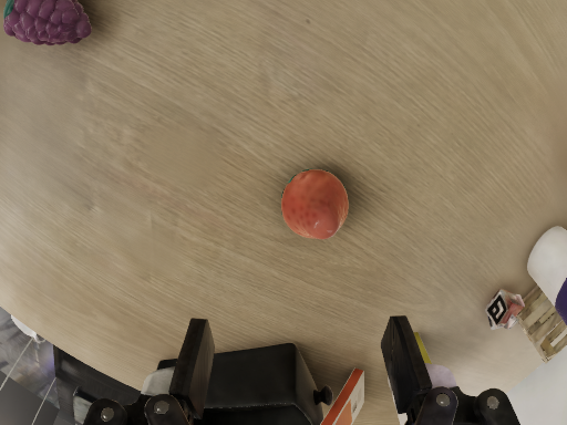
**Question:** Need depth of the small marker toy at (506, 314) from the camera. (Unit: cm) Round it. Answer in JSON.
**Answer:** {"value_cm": 23}

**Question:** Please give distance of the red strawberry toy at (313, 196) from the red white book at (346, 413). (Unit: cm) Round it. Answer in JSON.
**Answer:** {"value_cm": 26}

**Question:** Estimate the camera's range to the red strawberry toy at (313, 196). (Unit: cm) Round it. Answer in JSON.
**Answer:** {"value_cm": 16}

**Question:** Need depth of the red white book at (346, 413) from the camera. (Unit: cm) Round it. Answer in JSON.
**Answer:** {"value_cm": 27}

